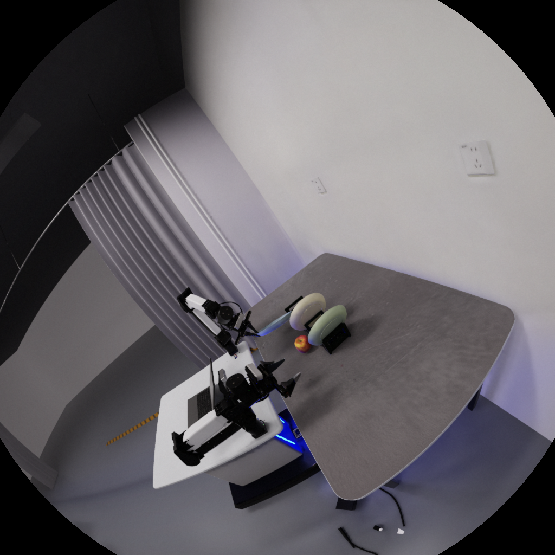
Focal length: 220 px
Operator: Check: point [288, 238] nearer than 350 cm to camera?
Robot: yep
Operator: Next: the green plate at [321, 327] or the cream plate at [318, 303], which is closer to the camera? Answer in a sentence.
Robot: Looking at the green plate at [321, 327] and the cream plate at [318, 303], what sits nearer the lens is the green plate.
Operator: From where this photo was taken, how far away is the black plate rack at [344, 333]? Answer in a sentence.
Robot: The camera sees the black plate rack at [344, 333] at a depth of 81.8 cm.
Operator: Is point [256, 391] less than 30 cm out from the lens?
Robot: nope
Operator: I'd like the distance from the camera to point [357, 310]. Answer in a sentence.
Robot: The range from the camera to point [357, 310] is 92.9 cm.
